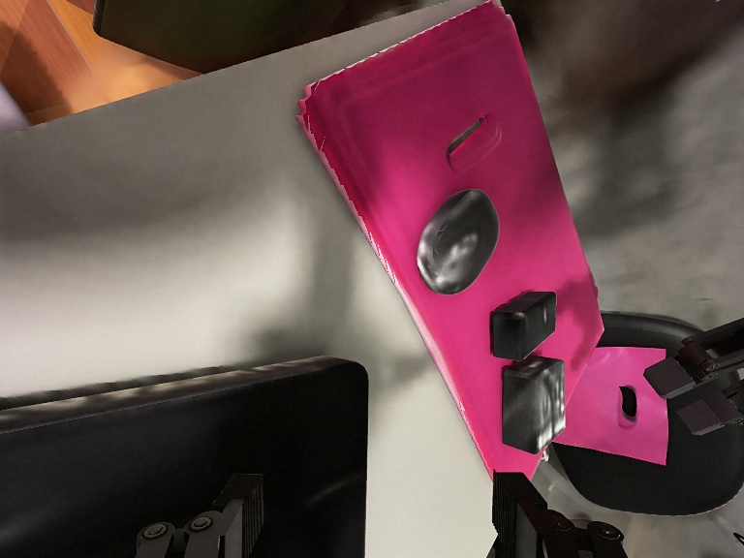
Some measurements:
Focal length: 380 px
- Quick one: lateral offset from the jaws to pixel (414, 326)?
- right by 3 centimetres
- Need to align with the black power adapters near (534, 314): what's my horizontal and vertical correction?
- right by 13 centimetres and up by 3 centimetres
- What's the fingertip-to-target distance if the target is pixel (728, 349)?
- approx. 21 centimetres
- Along the gripper's pointing direction, how far is the fingertip plane from the black power adapters near (534, 314)?
- approx. 19 centimetres
- How far is the fingertip position from pixel (194, 200)?
- approx. 15 centimetres
